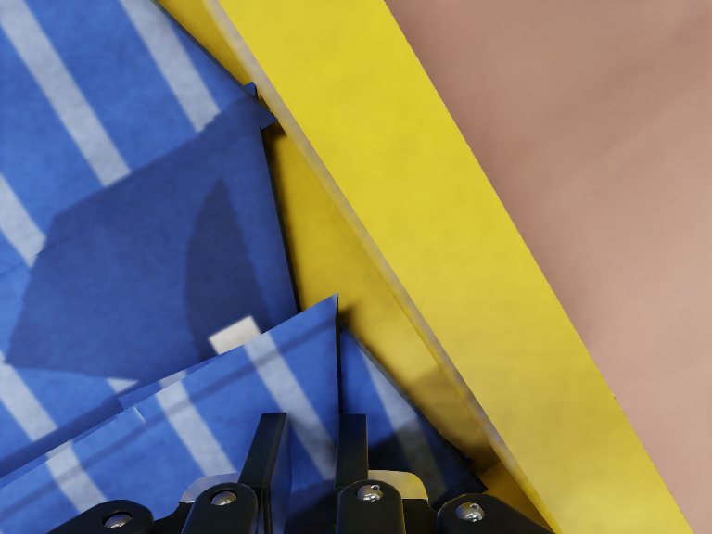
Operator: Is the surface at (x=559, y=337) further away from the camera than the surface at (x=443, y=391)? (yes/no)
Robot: No
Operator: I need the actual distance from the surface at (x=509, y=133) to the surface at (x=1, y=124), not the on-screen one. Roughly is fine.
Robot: My estimate is 0.13 m.
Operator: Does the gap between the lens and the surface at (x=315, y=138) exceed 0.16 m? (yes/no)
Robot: No
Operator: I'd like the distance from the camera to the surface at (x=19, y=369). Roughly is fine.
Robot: Its depth is about 0.15 m.
